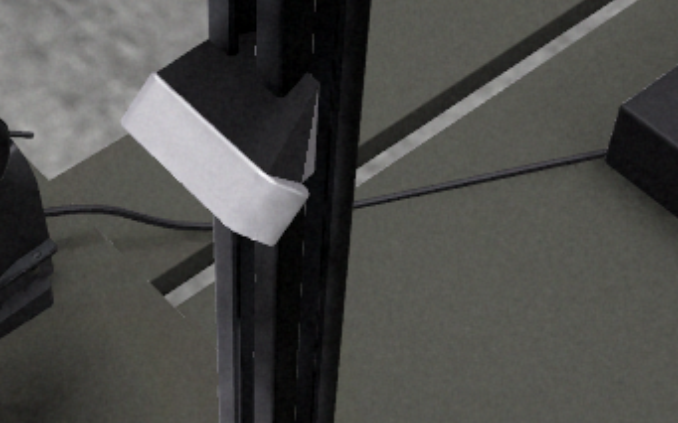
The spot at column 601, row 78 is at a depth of one hundred fourteen centimetres.
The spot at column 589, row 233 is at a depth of one hundred five centimetres.
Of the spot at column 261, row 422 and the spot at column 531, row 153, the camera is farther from the spot at column 531, row 153.
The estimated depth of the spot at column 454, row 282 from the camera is one hundred one centimetres.
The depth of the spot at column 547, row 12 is one hundred nineteen centimetres.
